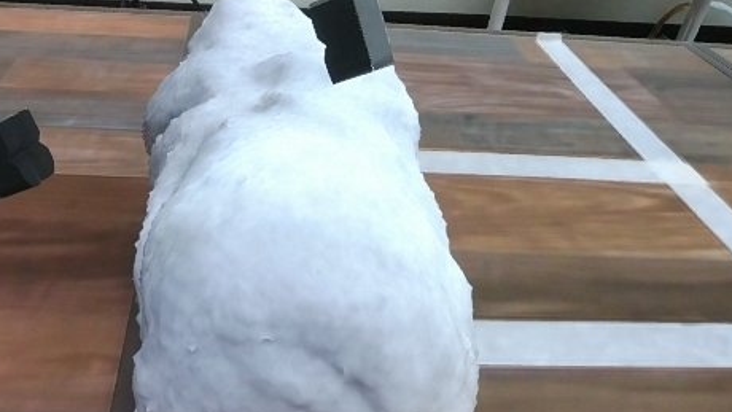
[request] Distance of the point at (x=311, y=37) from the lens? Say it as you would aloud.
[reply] twenty-eight centimetres
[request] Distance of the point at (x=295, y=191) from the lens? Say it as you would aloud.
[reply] seventeen centimetres
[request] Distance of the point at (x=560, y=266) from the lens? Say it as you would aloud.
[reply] thirty-three centimetres
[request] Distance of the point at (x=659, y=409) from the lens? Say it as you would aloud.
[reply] twenty-six centimetres
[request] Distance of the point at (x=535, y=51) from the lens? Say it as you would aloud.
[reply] fifty-nine centimetres
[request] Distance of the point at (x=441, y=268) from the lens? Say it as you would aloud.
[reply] nineteen centimetres
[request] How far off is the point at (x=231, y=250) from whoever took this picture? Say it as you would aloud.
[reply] fifteen centimetres
